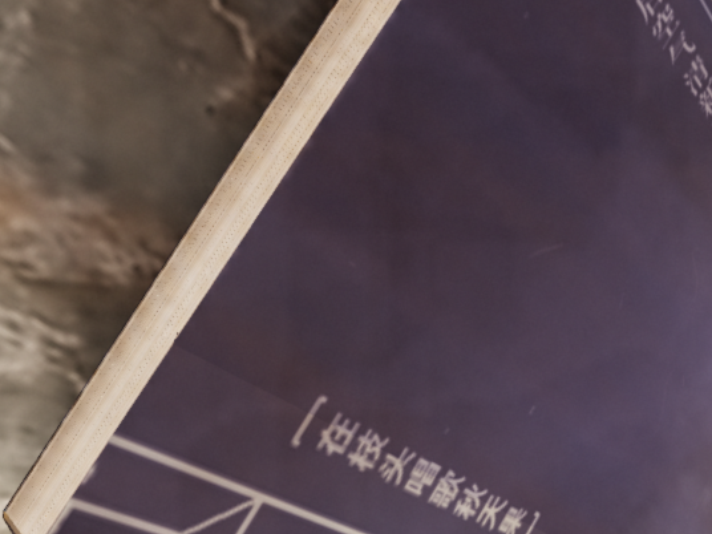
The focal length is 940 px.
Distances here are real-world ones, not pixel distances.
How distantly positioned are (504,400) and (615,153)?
0.03 m

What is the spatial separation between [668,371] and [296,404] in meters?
0.06

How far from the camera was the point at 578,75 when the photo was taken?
0.10 meters

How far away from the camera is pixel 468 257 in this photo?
0.317ft

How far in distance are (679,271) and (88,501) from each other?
0.258 ft

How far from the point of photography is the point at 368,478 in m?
0.10

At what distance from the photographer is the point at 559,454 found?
0.383ft

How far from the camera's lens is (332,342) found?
89 millimetres

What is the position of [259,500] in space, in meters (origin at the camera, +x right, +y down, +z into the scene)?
(-0.009, 0.022, 0.090)

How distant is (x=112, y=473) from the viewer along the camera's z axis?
80mm

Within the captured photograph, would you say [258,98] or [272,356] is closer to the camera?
[272,356]

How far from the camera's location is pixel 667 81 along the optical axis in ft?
0.35

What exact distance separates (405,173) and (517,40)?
1.8 centimetres

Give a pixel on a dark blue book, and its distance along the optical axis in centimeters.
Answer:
(464, 367), 10.1 centimeters

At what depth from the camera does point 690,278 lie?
12.3 centimetres

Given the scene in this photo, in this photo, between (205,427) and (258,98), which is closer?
(205,427)

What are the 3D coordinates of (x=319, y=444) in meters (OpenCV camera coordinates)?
(-0.003, 0.017, 0.092)
